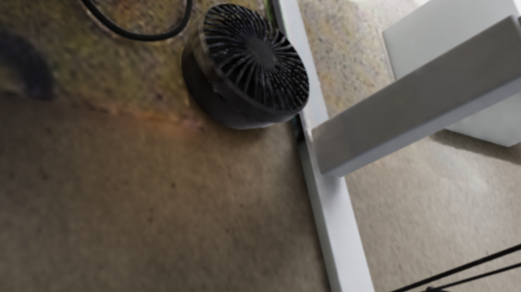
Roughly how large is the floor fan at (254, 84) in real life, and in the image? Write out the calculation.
Physical span ≈ 19.3 cm
Opposite edges: (193, 23), (289, 119)
Apparent span = √((289 - 193)² + (119 - 23)²) = 136 px
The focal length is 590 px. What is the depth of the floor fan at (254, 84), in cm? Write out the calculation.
Distance = focal length · physical span / apparent span = 590 · 19.3 / 136 = 83.7 cm
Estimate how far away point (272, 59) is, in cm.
87.3
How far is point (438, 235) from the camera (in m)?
1.093
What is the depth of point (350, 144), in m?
0.875
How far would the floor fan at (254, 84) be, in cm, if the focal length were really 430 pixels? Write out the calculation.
Distance = focal length · physical span / apparent span = 430 · 19.3 / 136 = 61.0 cm
